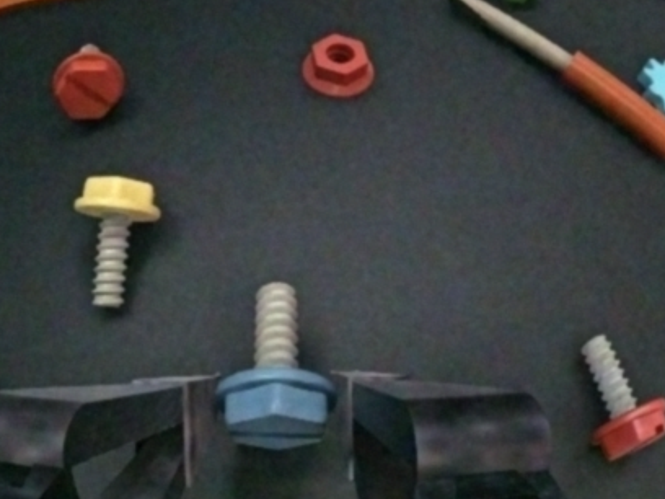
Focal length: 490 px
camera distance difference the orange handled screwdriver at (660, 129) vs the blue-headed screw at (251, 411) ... 9.9 centimetres
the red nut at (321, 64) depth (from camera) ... 21.1 centimetres
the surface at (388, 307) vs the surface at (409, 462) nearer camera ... the surface at (409, 462)
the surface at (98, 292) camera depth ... 16.4 centimetres
